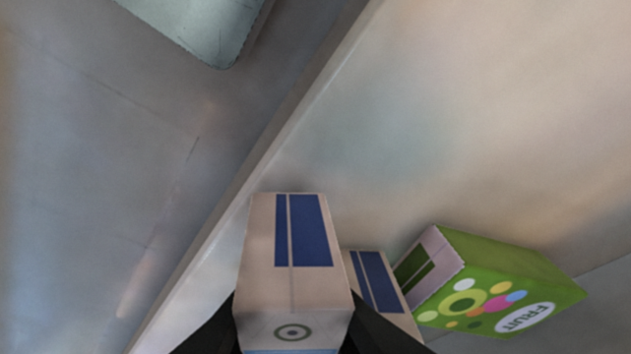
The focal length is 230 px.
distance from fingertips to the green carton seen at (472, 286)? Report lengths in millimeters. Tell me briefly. It measures 111 mm.
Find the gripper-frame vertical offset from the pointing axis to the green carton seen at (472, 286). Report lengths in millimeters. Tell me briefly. Go 20 mm down.
